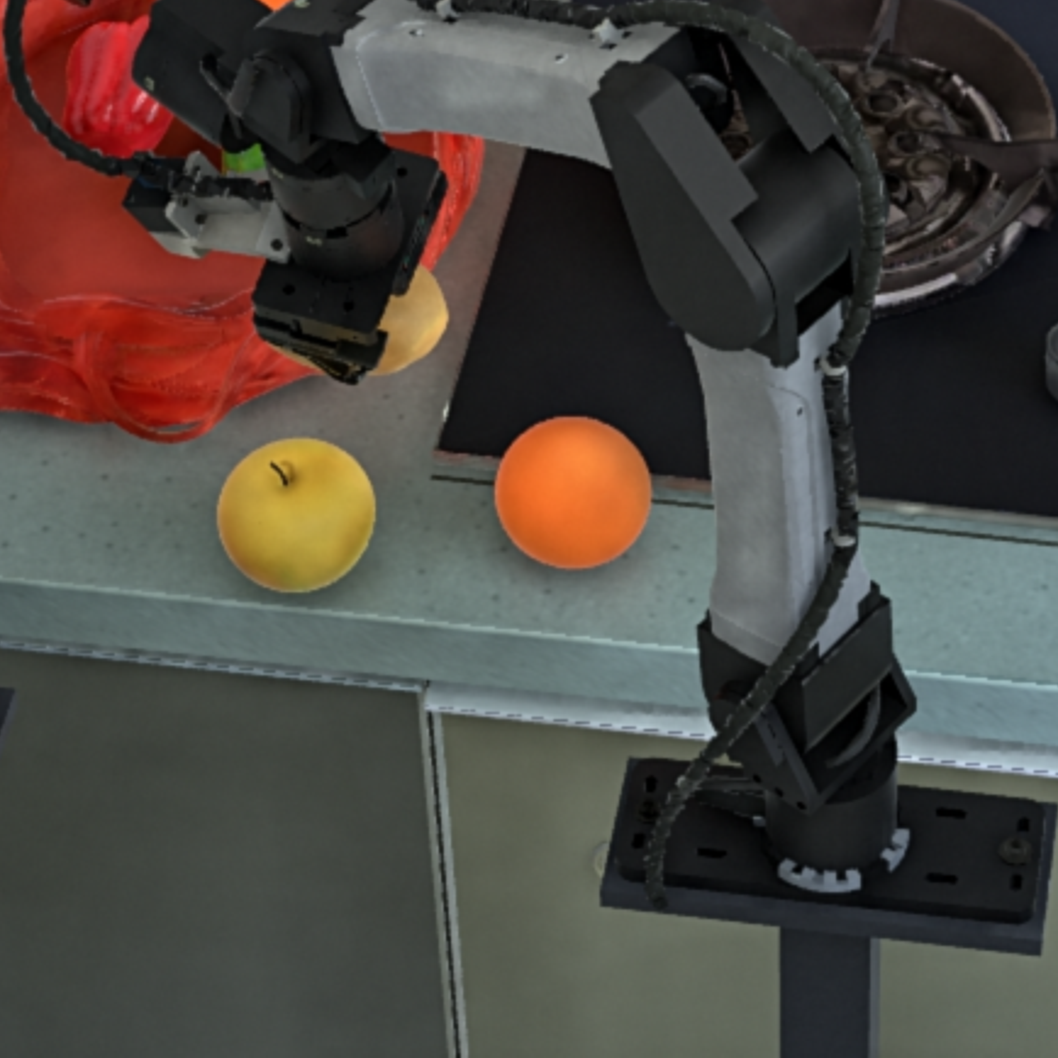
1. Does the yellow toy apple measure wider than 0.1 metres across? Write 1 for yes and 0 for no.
0
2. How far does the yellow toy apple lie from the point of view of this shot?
2.21 metres.
